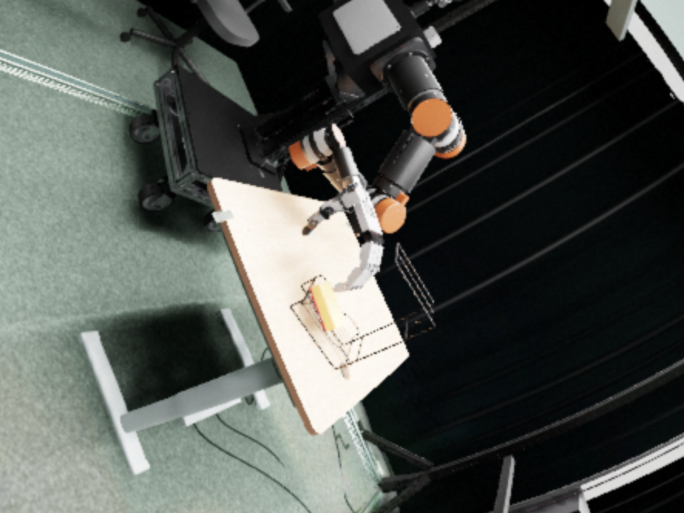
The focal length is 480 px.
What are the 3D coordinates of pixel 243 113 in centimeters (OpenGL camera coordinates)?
(-43.1, 62.1, -198.7)

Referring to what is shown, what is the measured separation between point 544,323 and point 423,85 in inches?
58.40

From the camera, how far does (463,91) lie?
2.666 meters

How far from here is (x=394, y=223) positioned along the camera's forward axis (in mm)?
1281

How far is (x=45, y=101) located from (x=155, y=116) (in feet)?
1.474

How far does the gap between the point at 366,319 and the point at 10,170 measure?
47.38 inches

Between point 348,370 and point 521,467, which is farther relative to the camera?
point 521,467

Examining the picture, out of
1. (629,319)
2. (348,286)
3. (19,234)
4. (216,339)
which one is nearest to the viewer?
(348,286)

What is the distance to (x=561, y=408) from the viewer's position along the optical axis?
7.255 feet

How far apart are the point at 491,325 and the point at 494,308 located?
0.095 metres

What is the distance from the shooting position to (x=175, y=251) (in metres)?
1.798

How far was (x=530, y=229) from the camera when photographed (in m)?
2.415

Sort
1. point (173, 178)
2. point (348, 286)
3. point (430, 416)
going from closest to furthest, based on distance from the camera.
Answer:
point (348, 286) < point (173, 178) < point (430, 416)

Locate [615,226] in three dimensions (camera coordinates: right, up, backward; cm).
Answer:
(137.8, 12.4, -213.8)

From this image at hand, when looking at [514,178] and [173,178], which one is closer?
[173,178]

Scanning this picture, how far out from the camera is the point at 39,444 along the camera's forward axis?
0.961m

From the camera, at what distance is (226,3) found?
2.150 meters

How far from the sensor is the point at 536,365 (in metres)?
2.290

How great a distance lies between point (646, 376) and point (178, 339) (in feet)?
7.071

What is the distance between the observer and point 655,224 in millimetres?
2051

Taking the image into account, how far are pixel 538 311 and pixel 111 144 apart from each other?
6.889 ft

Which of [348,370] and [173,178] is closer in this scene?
[348,370]

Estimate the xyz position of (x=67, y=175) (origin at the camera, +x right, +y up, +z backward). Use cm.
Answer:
(-93.5, 26.1, -142.1)
